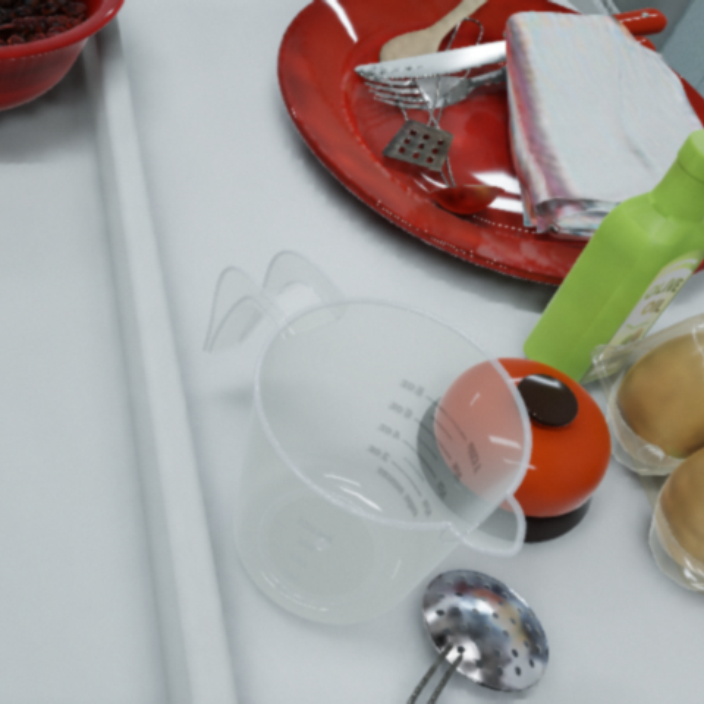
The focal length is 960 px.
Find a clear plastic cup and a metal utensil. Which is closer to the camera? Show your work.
Clear plastic cup: pixel (361, 500), depth ≈ 35.3 cm
Metal utensil: pixel (446, 59), depth ≈ 53.9 cm
Depths: 35.3 < 53.9
Closer to the camera: clear plastic cup
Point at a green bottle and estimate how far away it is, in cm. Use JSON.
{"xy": [594, 308], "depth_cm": 37.9}
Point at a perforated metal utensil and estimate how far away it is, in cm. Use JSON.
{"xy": [497, 637], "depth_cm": 31.6}
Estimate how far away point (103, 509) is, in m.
0.329
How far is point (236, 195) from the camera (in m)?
0.454
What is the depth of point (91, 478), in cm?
33.6
